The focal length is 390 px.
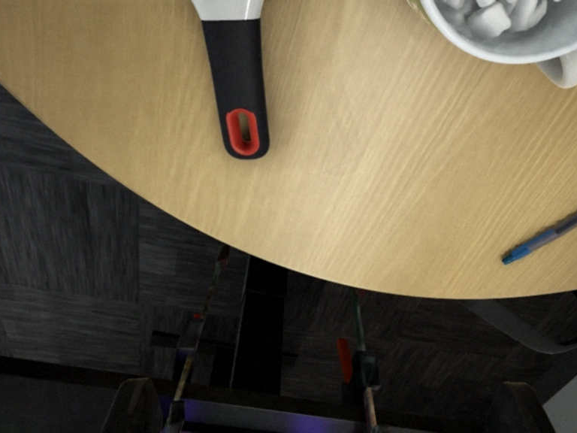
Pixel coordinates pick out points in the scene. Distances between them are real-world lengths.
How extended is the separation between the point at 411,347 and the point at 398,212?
1.407 metres

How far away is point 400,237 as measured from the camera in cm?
36.4

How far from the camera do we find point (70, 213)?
4.009 feet

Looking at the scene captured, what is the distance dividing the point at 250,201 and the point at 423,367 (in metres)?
1.596

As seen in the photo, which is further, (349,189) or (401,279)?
(401,279)

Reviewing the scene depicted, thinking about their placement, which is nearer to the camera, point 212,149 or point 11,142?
point 212,149

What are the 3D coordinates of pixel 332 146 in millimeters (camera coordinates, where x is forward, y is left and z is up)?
(312, -36, 56)

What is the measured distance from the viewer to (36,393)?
0.397 meters

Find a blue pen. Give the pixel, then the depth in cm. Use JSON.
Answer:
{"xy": [563, 228], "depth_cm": 34.1}

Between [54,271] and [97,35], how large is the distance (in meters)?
1.319

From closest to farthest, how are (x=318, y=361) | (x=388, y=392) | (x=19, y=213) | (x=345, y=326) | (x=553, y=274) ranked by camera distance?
1. (x=553, y=274)
2. (x=19, y=213)
3. (x=345, y=326)
4. (x=318, y=361)
5. (x=388, y=392)

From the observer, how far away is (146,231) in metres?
1.257

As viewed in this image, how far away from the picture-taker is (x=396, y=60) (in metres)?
0.271

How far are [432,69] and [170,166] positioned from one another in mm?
216

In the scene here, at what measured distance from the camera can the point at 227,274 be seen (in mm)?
1360

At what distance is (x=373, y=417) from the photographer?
413 mm

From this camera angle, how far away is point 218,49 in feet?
0.796

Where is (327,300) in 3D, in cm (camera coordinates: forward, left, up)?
(142.5, -14.7, -30.6)
